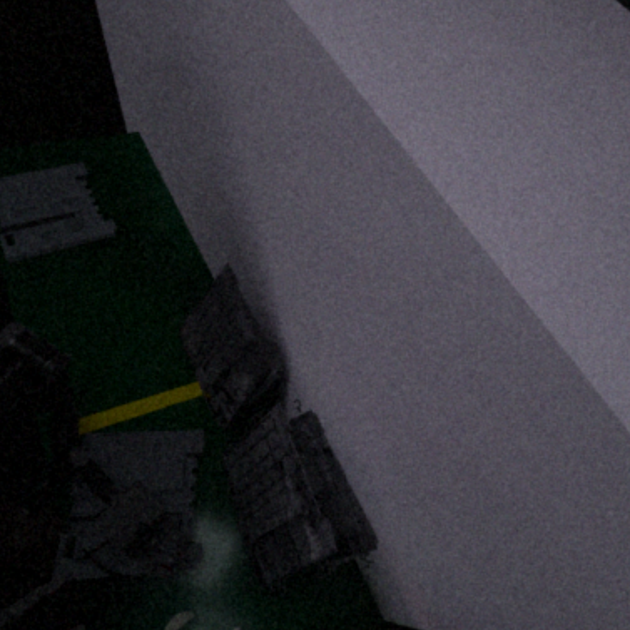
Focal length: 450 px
**Question:** Which is closer to the camera if you compare the spot at (x=40, y=582) and the large grey molded panel seen at (x=264, y=515)? Answer in a sentence.
**Answer:** Weighing the spot at (x=40, y=582) against the large grey molded panel seen at (x=264, y=515) for camera distance, the nearer is the large grey molded panel seen at (x=264, y=515).

**Question:** Which is further off, the spot at (x=266, y=550) or the light grey panel seen at (x=42, y=191)? Answer in a sentence.
**Answer:** Of the spot at (x=266, y=550) and the light grey panel seen at (x=42, y=191), the one sitting further away is the light grey panel seen at (x=42, y=191).

**Question:** Find the distance between the spot at (x=224, y=356) and the camera. Answer in feet. Answer in a sentence.
**Answer:** The distance between the lens and the spot at (x=224, y=356) is 4.8ft.

